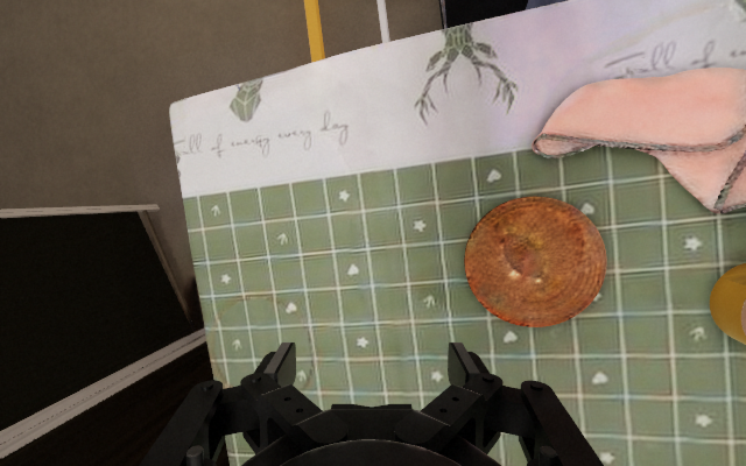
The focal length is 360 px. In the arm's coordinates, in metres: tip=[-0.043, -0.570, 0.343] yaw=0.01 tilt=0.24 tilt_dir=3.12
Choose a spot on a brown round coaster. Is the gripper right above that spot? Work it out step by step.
Brown round coaster: pixel (526, 253)
Going straight down, the gripper lands at: (421, 266)
Error right in the picture ~ 0.123 m
Error up in the picture ~ 0.023 m
Picture right, in the arm's axes = (cos(yaw), sin(yaw)) = (cos(0.01), sin(0.01)) = (1.000, 0.010)
Picture up, in the arm's axes = (-sin(yaw), cos(yaw)) = (-0.010, 1.000)
Move = error right * picture right + error up * picture up = 0.123 * (1.000, 0.010) + 0.023 * (-0.010, 1.000) = (0.123, 0.024) m
Target = tip + move = (-0.043, -0.570) + (0.123, 0.024) = (0.080, -0.546) m
Distance to move = sqrt(0.123**2 + 0.024**2) = 0.125 m
Lined up (within 0.02 m)? 0.125 >= 0.02, so no
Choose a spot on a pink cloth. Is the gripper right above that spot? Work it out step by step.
Pink cloth: pixel (656, 119)
Going straight down, the gripper lands at: (421, 266)
Error right in the picture ~ 0.240 m
Error up in the picture ~ 0.168 m
Picture right, in the arm's axes = (cos(yaw), sin(yaw)) = (cos(0.01), sin(0.01)) = (1.000, 0.010)
Picture up, in the arm's axes = (-sin(yaw), cos(yaw)) = (-0.010, 1.000)
Move = error right * picture right + error up * picture up = 0.240 * (1.000, 0.010) + 0.168 * (-0.010, 1.000) = (0.238, 0.170) m
Target = tip + move = (-0.043, -0.570) + (0.238, 0.170) = (0.195, -0.400) m
Distance to move = sqrt(0.238**2 + 0.170**2) = 0.292 m
Lined up (within 0.02 m)? 0.292 >= 0.02, so no
